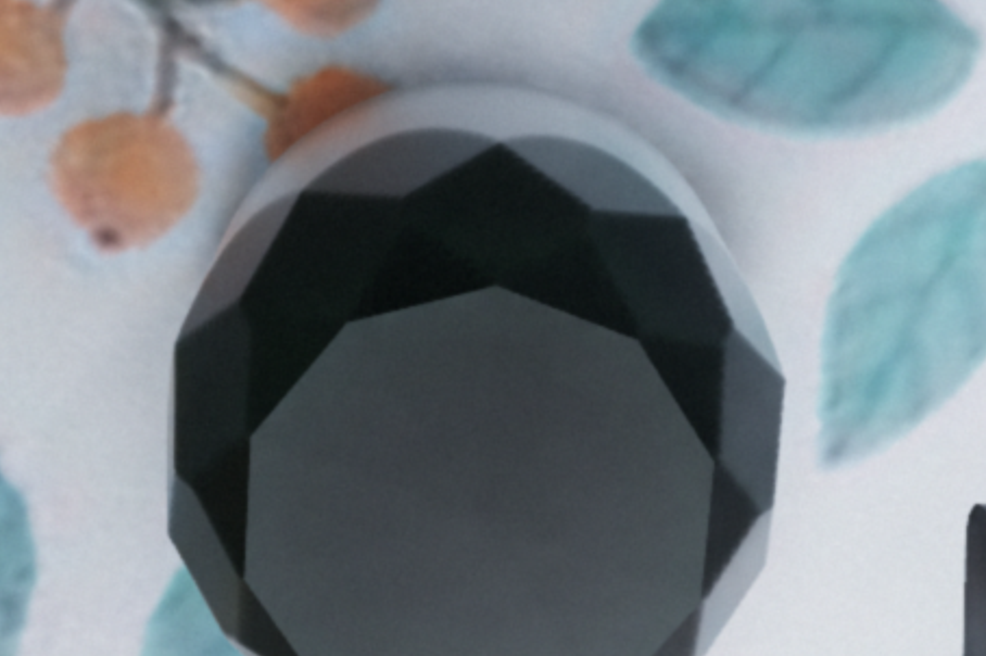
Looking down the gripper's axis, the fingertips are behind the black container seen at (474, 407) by 2.2cm.
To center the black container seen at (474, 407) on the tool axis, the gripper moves 0.0cm to the left and 1.1cm up.
